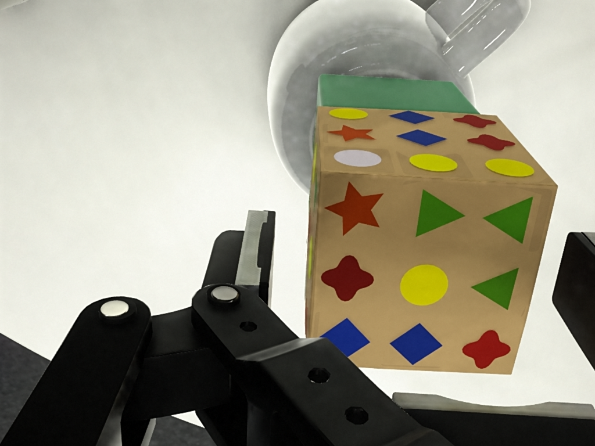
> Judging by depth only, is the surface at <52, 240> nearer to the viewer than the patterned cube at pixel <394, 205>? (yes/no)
no
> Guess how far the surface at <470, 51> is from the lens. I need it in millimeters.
approximately 244 millimeters
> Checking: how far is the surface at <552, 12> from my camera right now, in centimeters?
approximately 31.6 centimeters
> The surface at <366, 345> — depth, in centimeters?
approximately 16.1 centimeters
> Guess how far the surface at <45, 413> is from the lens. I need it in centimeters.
approximately 8.8 centimeters
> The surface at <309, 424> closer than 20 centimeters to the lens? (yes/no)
yes
